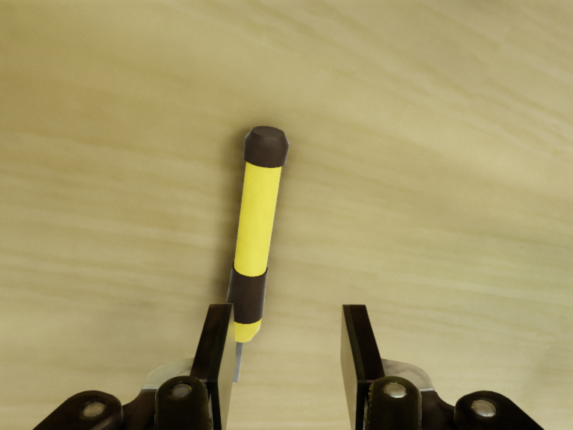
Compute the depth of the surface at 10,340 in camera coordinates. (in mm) roughly 177 mm
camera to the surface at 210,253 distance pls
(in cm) roughly 19.1 cm
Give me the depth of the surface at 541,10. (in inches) roughly 7.8 in
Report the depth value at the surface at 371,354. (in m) roughly 0.144 m
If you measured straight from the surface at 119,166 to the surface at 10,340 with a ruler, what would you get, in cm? roughly 6.9 cm
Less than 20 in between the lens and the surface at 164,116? yep
